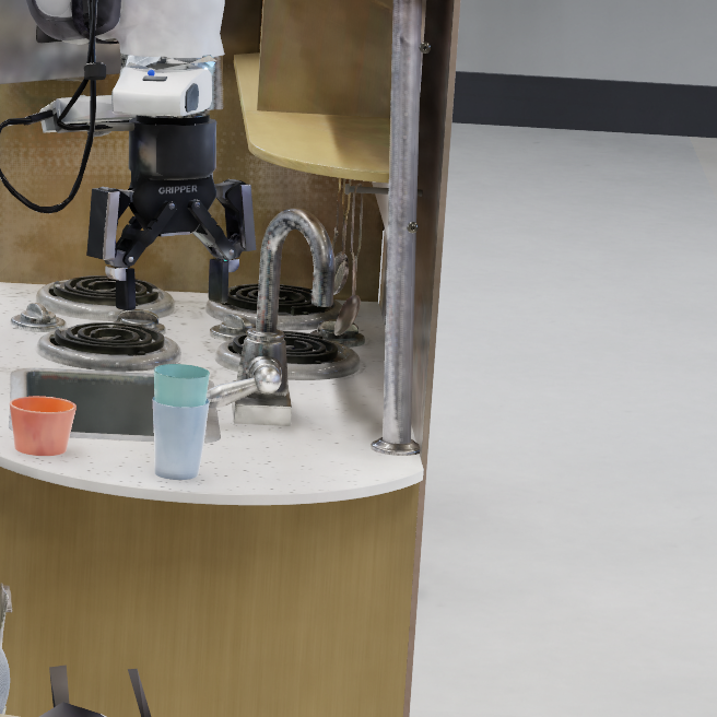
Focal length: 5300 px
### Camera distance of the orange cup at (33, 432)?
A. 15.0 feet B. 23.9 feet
A

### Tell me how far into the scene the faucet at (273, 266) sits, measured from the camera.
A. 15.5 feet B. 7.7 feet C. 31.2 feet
A

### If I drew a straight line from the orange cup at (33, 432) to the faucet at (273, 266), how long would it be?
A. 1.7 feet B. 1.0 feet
B

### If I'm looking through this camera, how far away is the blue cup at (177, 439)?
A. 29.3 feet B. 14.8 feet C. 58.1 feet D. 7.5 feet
B

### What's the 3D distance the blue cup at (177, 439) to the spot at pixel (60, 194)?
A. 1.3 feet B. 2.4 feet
B

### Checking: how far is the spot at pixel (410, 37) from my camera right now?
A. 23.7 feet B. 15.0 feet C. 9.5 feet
B

